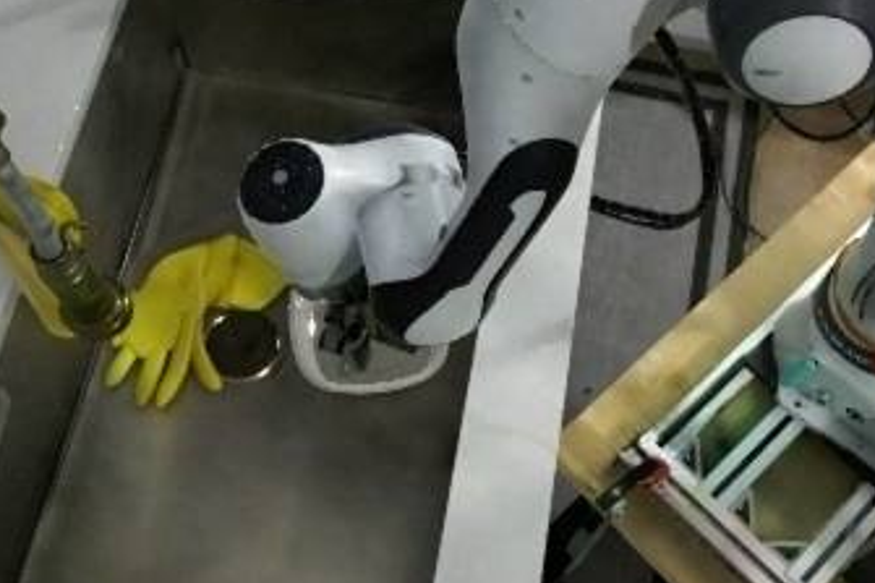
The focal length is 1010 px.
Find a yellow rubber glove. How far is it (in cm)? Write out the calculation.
Pixel: (184, 301)
Opposite edges: (135, 403), (239, 238)
Apparent size = sqrt((239 - 135)**2 + (403 - 238)**2) = 195 px
Actual size ~ 21.7 cm
Distance = focal length * actual size / apparent size = 1010 * 21.7 / 195 = 112.4 cm
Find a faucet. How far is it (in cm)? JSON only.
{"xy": [95, 296], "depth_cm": 72.2}
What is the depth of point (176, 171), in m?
1.188
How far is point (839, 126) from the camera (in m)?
2.226
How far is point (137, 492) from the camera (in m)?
1.045
